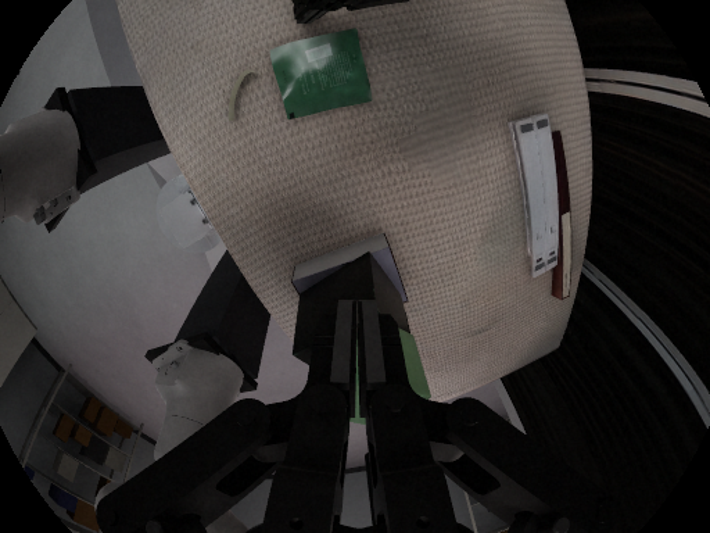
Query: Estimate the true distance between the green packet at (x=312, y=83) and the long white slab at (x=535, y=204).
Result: 33.3 cm
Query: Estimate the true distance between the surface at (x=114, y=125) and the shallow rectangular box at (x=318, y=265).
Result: 42.9 cm
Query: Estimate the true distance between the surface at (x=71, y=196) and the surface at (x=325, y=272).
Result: 42.7 cm
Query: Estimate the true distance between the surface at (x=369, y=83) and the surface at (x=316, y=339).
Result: 27.5 cm
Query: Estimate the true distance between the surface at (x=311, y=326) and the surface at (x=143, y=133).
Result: 47.4 cm
